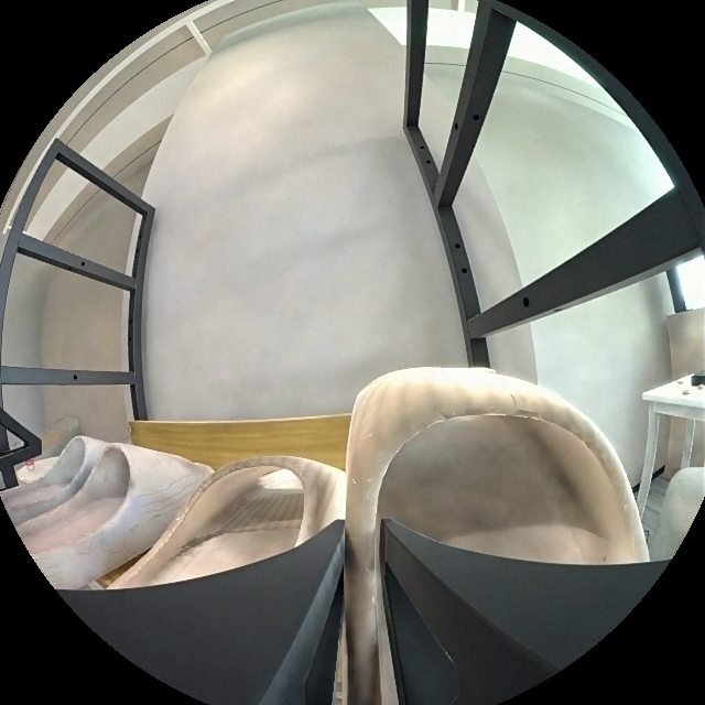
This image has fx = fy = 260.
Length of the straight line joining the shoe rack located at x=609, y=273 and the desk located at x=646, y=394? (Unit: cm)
109
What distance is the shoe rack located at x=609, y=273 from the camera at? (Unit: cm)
7
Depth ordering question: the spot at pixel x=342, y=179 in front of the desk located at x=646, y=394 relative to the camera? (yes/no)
Yes
